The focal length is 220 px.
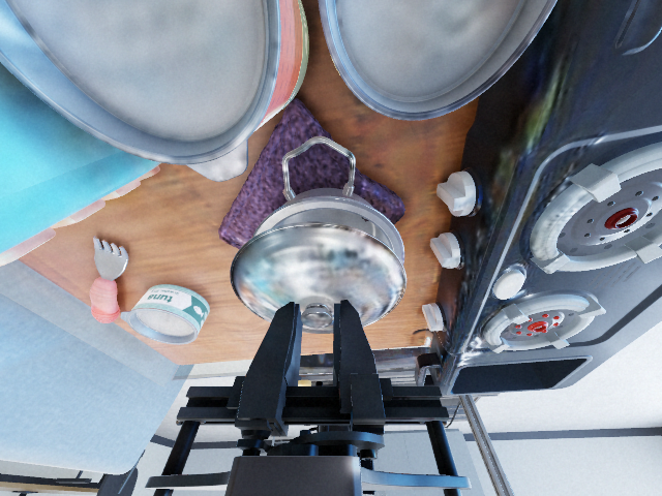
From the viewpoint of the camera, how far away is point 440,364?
264 mm

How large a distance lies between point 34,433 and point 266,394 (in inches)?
16.67

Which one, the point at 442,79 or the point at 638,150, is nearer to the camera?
the point at 442,79

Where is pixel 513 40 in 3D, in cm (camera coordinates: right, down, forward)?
(5.7, -6.5, 6.8)

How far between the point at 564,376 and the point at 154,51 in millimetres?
441

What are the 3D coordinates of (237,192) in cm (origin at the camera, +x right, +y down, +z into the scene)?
(-6.8, -4.0, 15.8)

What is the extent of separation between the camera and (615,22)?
7.3 cm

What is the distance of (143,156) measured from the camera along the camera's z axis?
0.062m

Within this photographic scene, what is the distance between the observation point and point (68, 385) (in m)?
0.291

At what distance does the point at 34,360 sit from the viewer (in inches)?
10.36

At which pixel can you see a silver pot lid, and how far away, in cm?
(307, 270), 10.1 cm

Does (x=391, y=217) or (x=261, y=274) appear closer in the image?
(x=261, y=274)

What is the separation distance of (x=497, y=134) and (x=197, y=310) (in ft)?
0.914

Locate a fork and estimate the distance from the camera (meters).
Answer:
[104,286], 0.205 meters

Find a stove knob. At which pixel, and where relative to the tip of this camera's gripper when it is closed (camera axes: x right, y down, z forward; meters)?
[457, 188], offset (0.086, -0.072, 0.016)

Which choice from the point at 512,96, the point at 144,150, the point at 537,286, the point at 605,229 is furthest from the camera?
the point at 537,286

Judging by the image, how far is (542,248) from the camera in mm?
129

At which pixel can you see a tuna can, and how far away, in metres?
(166,308), 0.203 metres

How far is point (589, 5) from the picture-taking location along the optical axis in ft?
0.231

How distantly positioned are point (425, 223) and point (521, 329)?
0.132m

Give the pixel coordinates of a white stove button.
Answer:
(503,285)

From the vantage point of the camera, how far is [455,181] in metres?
0.136
